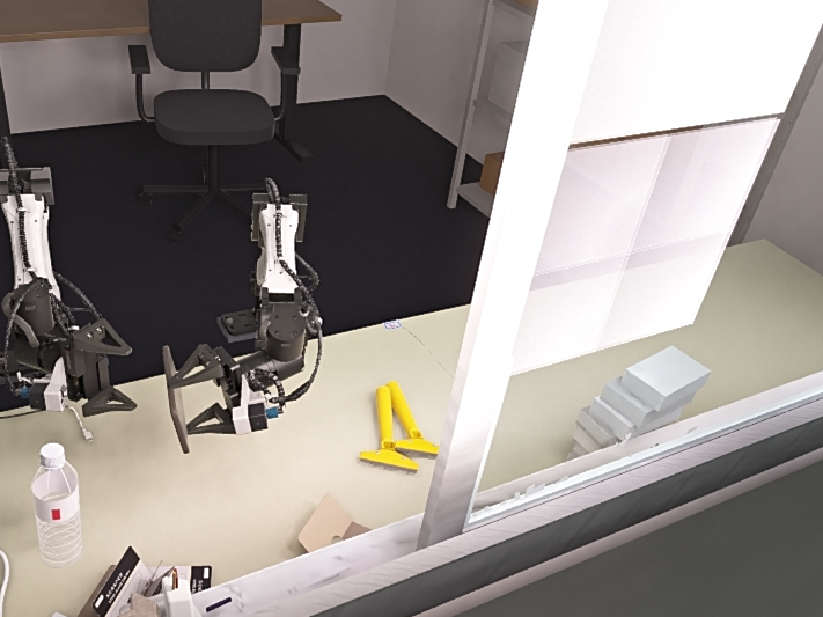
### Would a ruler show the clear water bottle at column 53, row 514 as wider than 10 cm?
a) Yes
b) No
b) No

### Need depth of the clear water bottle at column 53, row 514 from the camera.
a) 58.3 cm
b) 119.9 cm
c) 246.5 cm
b) 119.9 cm

